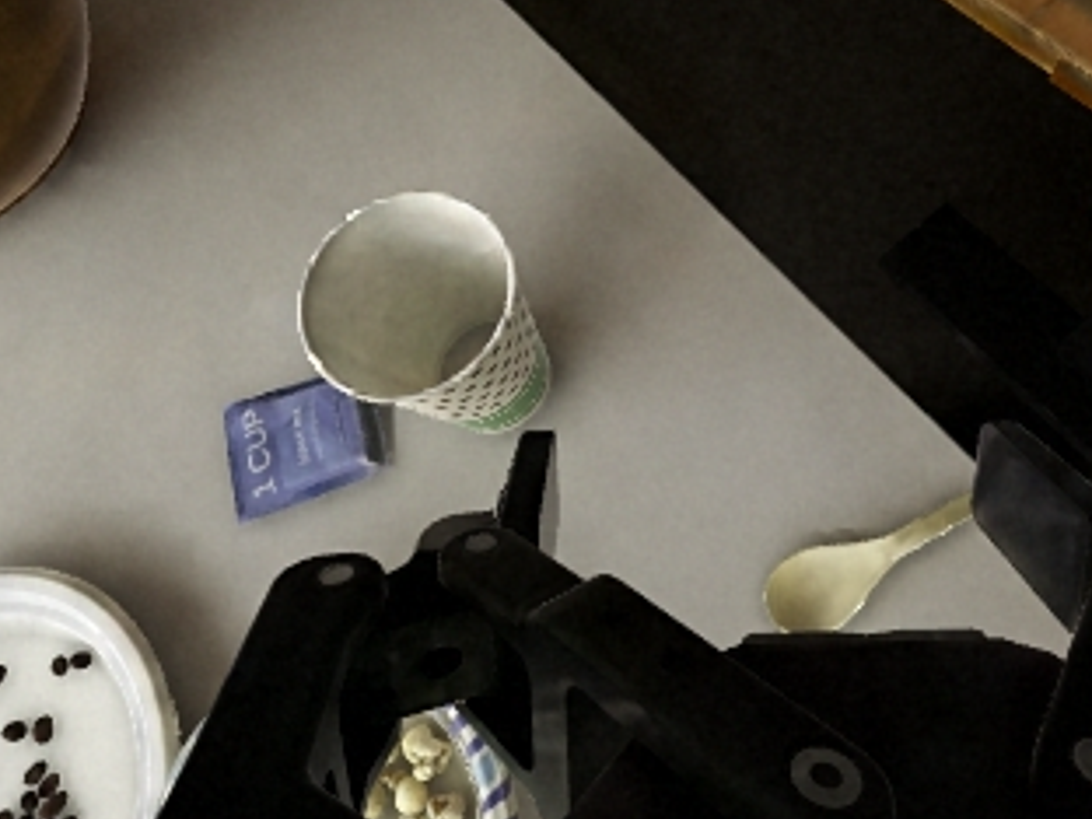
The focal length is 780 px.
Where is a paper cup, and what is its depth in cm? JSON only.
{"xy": [397, 323], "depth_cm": 36.7}
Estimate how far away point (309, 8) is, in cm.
52.3
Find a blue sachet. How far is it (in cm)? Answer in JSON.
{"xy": [327, 442], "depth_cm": 39.7}
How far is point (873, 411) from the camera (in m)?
0.377
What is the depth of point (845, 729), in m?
0.081
